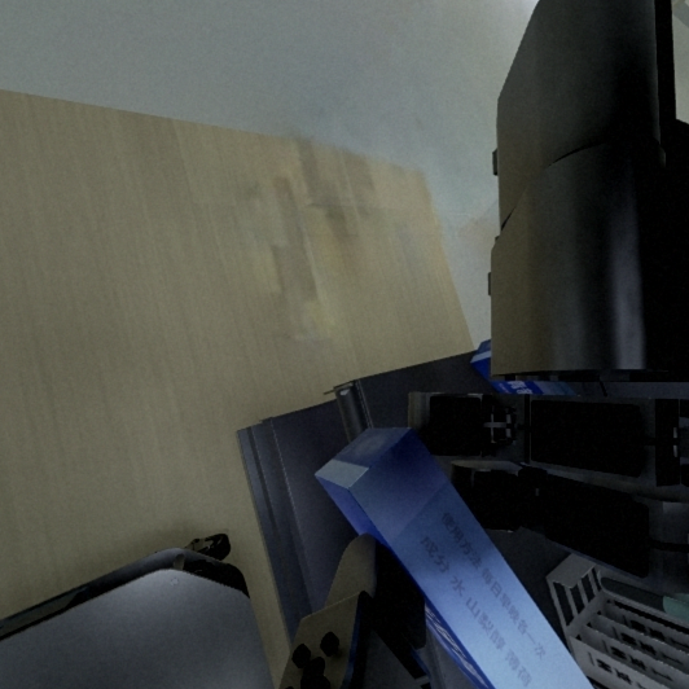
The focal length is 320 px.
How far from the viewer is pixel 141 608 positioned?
1.912 feet

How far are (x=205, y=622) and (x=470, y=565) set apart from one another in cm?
76.9

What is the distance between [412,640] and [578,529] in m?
0.064

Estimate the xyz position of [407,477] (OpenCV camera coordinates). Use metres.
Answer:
(0.021, 0.044, 0.097)

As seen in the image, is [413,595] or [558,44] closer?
[558,44]

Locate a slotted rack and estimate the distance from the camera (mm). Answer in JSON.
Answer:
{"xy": [566, 570], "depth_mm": 256}

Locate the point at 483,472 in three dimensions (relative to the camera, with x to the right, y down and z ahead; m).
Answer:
(0.054, 0.050, 0.113)

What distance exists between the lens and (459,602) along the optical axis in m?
0.092

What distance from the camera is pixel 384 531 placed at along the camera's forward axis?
0.296ft

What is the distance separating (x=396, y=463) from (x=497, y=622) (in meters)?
0.066

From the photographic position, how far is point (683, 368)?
0.055 m

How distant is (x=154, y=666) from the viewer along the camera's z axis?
563 mm

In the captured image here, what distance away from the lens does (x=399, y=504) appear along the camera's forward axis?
3.70 inches

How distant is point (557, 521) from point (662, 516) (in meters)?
0.030

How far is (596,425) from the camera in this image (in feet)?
0.286

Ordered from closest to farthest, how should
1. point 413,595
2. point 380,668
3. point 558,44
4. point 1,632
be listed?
point 558,44, point 380,668, point 413,595, point 1,632

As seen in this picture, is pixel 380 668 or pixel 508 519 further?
pixel 508 519

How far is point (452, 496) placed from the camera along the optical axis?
0.100 meters
